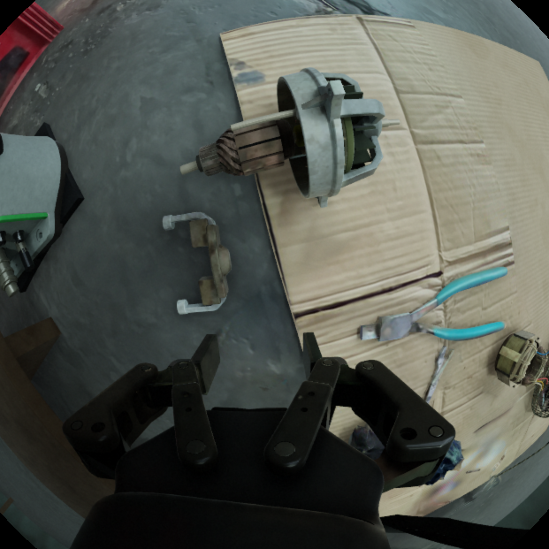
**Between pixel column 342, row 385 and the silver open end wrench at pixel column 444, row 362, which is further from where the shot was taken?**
The silver open end wrench at pixel column 444, row 362.

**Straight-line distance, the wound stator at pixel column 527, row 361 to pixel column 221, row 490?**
15.8 inches.

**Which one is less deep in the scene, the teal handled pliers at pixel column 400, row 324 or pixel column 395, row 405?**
Pixel column 395, row 405.

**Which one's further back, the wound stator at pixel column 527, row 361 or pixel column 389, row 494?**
Pixel column 389, row 494.

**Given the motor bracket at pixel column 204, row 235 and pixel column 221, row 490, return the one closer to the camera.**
Pixel column 221, row 490.

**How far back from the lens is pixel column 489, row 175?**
8.9 inches.

